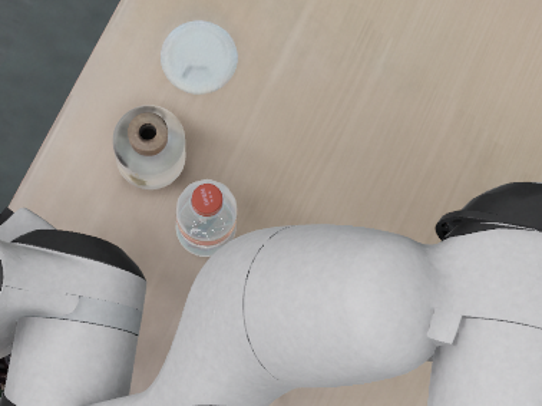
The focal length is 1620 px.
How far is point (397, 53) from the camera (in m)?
1.70
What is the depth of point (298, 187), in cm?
165.6
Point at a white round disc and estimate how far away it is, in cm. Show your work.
Location: (182, 52)
Edge pixels: (172, 30), (225, 84)
Span in the image = √((225 - 172)² + (84 - 30)²) = 76 px
Physical span ≈ 7.9 cm
Depth = focal length · physical span / span in the image = 1620 · 7.9 / 76 = 168.4 cm
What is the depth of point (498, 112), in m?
1.70
